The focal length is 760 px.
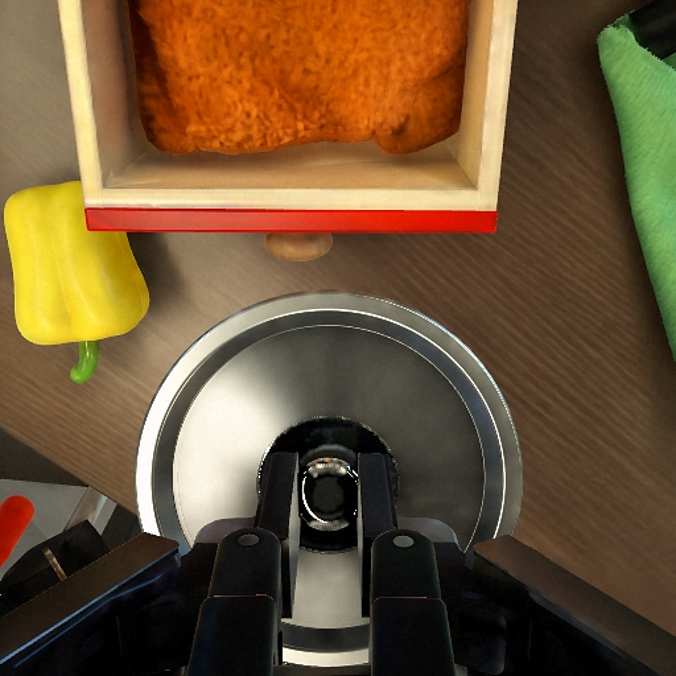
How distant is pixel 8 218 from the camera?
0.265m

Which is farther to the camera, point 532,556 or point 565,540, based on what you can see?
point 565,540

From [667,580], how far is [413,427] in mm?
230

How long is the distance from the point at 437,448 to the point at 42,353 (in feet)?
0.636

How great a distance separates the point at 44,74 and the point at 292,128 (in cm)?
11.5

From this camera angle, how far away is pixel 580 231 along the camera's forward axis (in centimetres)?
30.3

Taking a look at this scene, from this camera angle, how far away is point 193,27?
0.214m

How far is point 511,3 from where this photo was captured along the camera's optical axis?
0.189 m

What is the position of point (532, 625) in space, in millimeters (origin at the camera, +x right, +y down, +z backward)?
(37, 54, -143)

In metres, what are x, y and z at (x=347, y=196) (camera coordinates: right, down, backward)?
(0.003, -0.039, -0.208)

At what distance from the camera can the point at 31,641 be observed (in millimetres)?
116

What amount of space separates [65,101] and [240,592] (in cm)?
22.1

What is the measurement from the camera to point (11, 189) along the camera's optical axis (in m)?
0.295

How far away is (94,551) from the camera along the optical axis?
0.384 meters

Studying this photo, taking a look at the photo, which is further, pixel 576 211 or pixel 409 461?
pixel 576 211

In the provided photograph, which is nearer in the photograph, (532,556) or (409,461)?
(532,556)

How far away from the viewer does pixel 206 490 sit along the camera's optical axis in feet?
0.641
